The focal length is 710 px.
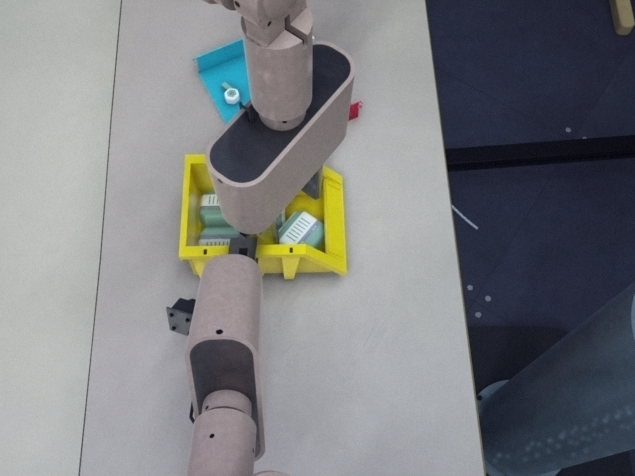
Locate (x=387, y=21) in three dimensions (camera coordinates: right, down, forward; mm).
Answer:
(89, -274, 899)

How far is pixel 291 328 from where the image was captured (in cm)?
74.2

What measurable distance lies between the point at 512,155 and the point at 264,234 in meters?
1.03

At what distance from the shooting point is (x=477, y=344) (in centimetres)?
151.5

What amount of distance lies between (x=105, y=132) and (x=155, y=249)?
0.17 metres

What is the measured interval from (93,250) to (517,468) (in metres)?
0.91

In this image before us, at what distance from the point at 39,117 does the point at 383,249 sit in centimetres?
43.5

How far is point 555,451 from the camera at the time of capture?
1.09 metres

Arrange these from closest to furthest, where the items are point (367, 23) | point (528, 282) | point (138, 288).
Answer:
point (138, 288)
point (367, 23)
point (528, 282)

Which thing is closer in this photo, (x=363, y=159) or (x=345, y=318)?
(x=345, y=318)

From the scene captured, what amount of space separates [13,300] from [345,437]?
37.6cm

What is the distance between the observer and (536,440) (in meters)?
1.11

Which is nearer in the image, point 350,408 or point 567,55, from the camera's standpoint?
point 350,408

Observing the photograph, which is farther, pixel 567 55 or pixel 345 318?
pixel 567 55

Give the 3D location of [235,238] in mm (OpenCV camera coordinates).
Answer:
(-79, 1, 688)

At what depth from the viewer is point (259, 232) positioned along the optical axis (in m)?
0.62

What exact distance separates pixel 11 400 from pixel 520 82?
1497mm

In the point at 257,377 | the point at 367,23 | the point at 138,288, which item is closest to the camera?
the point at 257,377

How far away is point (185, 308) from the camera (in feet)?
2.01

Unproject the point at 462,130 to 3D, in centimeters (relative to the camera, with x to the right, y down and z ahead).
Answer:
(36.1, -26.8, 176.8)

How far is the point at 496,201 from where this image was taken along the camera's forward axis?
5.550ft

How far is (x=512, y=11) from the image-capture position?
1.91 m

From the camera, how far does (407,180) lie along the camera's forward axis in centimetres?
81.1
